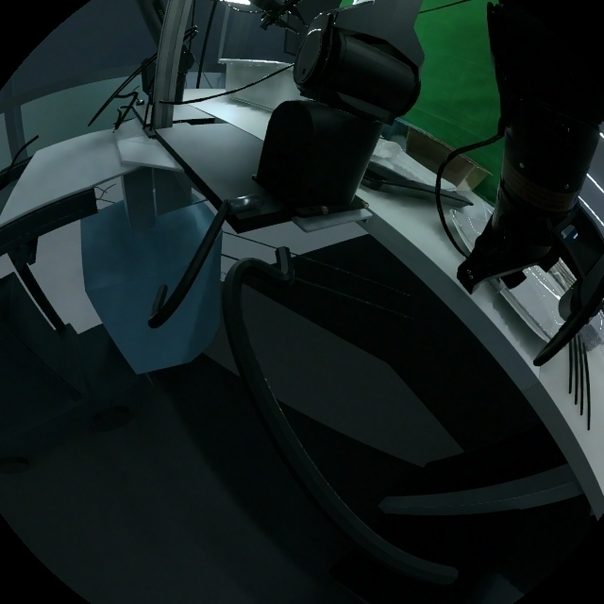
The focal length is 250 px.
Query: Which one is more in the foreground, pixel (369, 99) or pixel (451, 137)?
Result: In the comparison between pixel (369, 99) and pixel (451, 137), the closer to the camera is pixel (369, 99).
Query: Is pixel (71, 175) further back in the scene than pixel (128, 495)?
Result: No.
Query: From this vantage point, how far off is pixel (336, 545)? Give it in m.
Result: Pixel (336, 545) has a depth from the camera of 0.544 metres.
